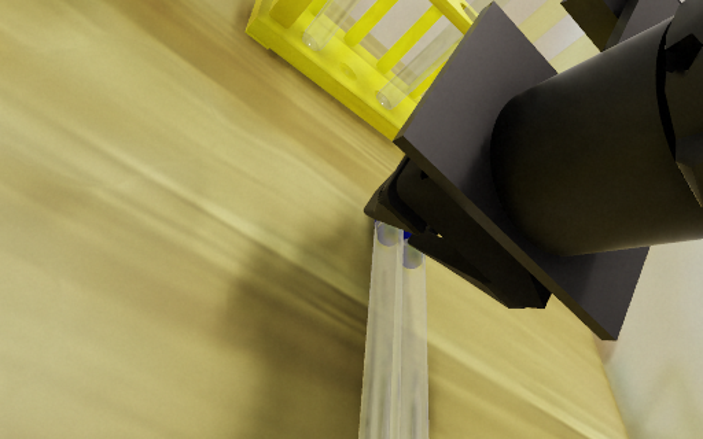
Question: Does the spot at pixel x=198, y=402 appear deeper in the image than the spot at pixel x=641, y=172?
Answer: Yep

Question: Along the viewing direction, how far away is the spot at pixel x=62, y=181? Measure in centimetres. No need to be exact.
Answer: About 17 cm

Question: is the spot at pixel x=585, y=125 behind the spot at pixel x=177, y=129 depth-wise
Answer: Nope

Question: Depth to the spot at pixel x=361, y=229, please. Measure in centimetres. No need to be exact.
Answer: About 28 cm

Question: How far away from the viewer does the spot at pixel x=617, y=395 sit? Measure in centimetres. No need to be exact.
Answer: About 39 cm

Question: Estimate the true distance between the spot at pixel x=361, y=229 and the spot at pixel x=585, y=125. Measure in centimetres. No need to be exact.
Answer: About 16 cm

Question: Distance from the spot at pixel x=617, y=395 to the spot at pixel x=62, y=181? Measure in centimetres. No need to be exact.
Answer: About 40 cm

